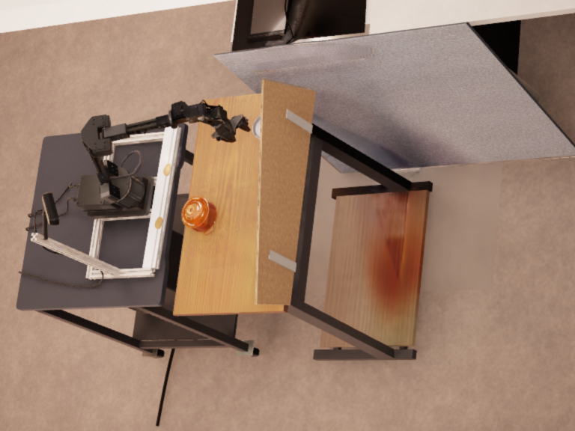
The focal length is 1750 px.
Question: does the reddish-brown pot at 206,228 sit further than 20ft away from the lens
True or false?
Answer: false

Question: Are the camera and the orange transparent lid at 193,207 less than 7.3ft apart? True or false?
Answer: false

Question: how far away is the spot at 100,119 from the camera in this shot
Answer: I'd estimate 14.4ft.

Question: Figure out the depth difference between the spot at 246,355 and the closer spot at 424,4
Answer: Looks like 2.7ft.

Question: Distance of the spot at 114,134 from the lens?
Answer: It's 14.4ft away.

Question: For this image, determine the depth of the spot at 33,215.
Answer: Roughly 16.4ft from the viewpoint.

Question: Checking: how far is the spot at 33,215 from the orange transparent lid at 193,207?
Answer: Close to 2.2ft.

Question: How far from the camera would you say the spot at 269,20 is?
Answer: The spot at 269,20 sits about 15.2ft away.

